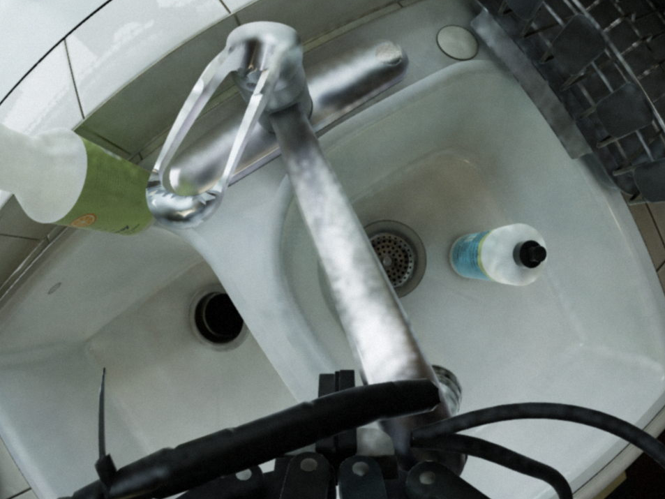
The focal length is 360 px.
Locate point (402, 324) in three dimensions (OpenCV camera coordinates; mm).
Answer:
(27, 29, 134)

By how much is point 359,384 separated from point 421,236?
0.237 meters

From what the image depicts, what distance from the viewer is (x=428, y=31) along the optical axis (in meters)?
0.313

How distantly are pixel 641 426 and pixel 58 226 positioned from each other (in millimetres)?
703

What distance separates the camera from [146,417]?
55.1 centimetres

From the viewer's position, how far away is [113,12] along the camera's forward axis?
0.770 feet

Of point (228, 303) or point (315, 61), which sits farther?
point (228, 303)

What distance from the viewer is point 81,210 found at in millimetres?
207

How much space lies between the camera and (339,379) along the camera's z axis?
0.126 m

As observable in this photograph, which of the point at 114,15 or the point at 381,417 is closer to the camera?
the point at 381,417

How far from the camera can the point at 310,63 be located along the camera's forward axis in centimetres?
31.4

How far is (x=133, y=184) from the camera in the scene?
258 mm

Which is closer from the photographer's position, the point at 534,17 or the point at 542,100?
the point at 534,17

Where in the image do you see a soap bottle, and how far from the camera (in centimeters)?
(478, 255), 37.0 centimeters

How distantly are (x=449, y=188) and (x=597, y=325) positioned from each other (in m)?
0.303

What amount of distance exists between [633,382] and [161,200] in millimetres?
515

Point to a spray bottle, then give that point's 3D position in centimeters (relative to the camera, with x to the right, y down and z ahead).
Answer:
[58,176], at (-17.1, -4.5, 17.8)

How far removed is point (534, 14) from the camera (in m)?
0.215

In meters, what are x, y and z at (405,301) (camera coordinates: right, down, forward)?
(0.103, 0.073, 0.498)
